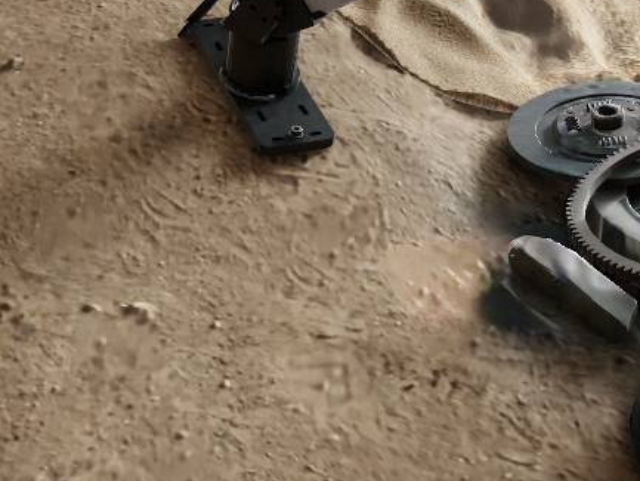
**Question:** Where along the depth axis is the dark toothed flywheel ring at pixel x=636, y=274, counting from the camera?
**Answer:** It's 5 feet away.

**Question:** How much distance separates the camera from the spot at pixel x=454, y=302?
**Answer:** Roughly 6 feet from the viewpoint.

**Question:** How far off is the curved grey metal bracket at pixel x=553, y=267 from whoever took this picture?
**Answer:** That's 6 feet.

